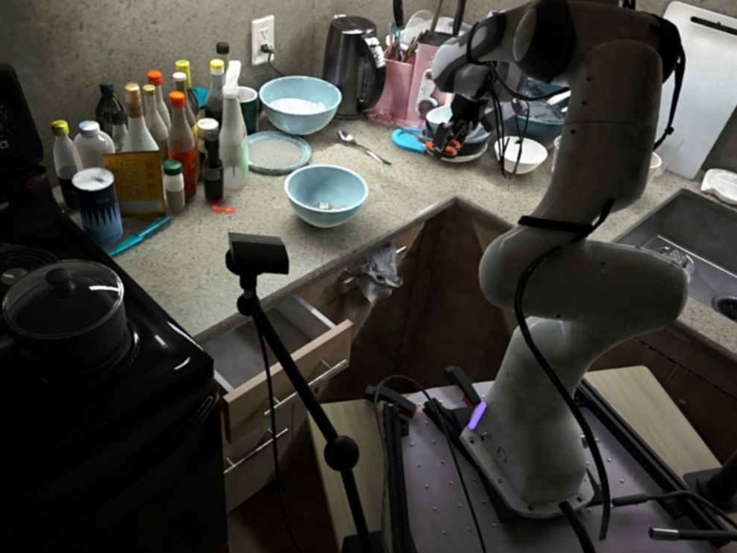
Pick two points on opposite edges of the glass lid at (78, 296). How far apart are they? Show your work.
Actual span ≈ 18.9 cm
Opposite edges: (1, 312), (122, 288)
Span in the image = √((122 − 1)² + (312 − 288)²) = 123 px
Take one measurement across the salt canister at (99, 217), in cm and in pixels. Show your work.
Actual span ≈ 16.0 cm
Opposite edges: (90, 168), (104, 244)
Span in the image = √((104 − 90)² + (244 − 168)²) = 77 px
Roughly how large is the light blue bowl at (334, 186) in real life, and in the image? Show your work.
Actual span ≈ 17.3 cm
Opposite edges: (287, 195), (367, 195)
Span in the image = 367 − 287 = 80 px
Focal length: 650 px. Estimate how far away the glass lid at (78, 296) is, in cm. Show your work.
Depth = focal length × actual span / span in the image = 650 × 18.9 / 123 = 99.9 cm
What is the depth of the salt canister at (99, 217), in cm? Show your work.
Depth = focal length × actual span / span in the image = 650 × 16.0 / 77 = 135.1 cm
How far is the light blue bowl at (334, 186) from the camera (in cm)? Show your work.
Depth = focal length × actual span / span in the image = 650 × 17.3 / 80 = 140.6 cm
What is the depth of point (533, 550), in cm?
96.2
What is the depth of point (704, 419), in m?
1.358
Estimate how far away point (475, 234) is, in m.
1.620
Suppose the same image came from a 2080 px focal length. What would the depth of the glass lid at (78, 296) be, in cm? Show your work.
Depth = focal length × actual span / span in the image = 2080 × 18.9 / 123 = 319.6 cm
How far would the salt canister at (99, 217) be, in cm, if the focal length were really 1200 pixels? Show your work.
Depth = focal length × actual span / span in the image = 1200 × 16.0 / 77 = 249.4 cm
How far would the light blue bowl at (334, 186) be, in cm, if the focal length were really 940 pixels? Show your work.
Depth = focal length × actual span / span in the image = 940 × 17.3 / 80 = 203.3 cm
